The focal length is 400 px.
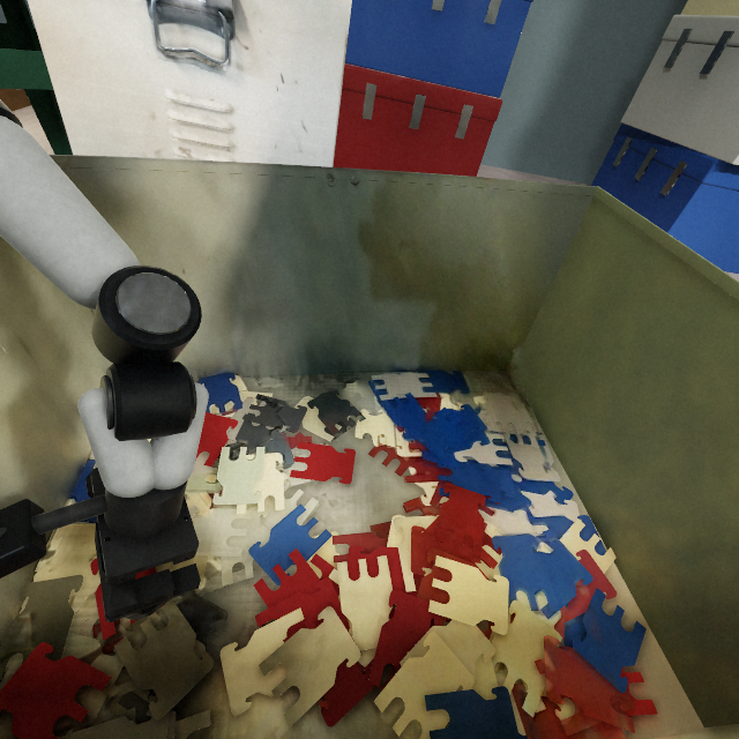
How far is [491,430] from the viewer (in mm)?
594

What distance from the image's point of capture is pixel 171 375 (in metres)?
0.292

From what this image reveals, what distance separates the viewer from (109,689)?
1.117ft

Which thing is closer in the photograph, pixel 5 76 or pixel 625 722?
pixel 625 722

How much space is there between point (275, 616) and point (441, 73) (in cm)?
187.4

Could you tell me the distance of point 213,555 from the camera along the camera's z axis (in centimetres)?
42.7

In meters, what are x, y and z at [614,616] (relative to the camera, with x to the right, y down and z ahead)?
(0.262, 0.264, 0.423)

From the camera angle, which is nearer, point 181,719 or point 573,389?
point 181,719

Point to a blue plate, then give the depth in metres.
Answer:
[605, 632], 0.409 metres

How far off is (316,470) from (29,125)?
1850mm

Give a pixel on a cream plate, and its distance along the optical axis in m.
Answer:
[476, 598], 0.410 m

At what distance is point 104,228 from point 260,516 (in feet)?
1.123

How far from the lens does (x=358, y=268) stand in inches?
21.03

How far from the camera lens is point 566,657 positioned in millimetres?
387

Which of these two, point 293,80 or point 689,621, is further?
point 293,80

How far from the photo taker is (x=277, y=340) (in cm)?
59.7

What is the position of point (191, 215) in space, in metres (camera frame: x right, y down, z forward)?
(-0.206, -0.178, 0.456)

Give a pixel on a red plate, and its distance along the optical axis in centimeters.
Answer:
(587,693), 36.9 centimeters

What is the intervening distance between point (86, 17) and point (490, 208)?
49.8cm

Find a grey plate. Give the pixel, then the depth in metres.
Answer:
[52, 619], 0.372 metres

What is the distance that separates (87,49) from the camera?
0.446 meters
